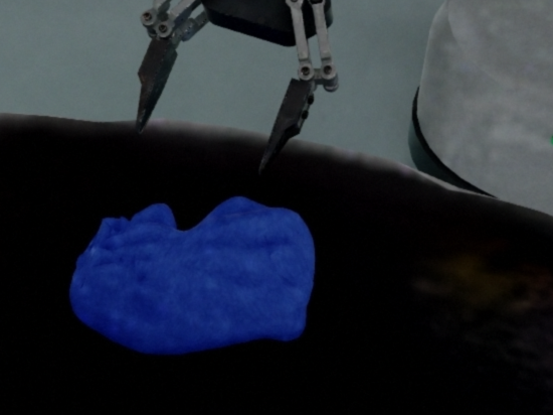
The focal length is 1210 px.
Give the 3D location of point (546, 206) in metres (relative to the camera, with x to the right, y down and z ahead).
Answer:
(0.302, -0.001, 1.356)

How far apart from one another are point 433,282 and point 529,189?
59.1cm

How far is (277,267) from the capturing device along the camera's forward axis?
0.76m

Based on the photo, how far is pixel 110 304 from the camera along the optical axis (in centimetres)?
74.2

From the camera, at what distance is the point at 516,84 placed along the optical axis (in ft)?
4.27

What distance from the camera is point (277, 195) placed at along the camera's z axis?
0.85 meters

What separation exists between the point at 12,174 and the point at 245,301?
21.4 cm

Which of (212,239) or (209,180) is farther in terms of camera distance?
(209,180)

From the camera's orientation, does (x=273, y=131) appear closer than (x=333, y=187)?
Yes

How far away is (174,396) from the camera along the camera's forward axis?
725mm

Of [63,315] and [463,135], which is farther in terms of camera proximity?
[463,135]

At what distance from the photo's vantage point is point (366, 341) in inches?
29.92

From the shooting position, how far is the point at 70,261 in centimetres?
79.2

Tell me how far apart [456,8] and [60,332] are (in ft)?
2.56

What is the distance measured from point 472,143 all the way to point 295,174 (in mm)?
543

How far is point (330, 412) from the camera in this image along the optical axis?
0.72 meters

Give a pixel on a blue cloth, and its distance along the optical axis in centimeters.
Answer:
(252, 262), 76.1 centimeters

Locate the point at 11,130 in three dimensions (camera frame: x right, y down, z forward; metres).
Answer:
(-0.196, -0.057, 0.892)
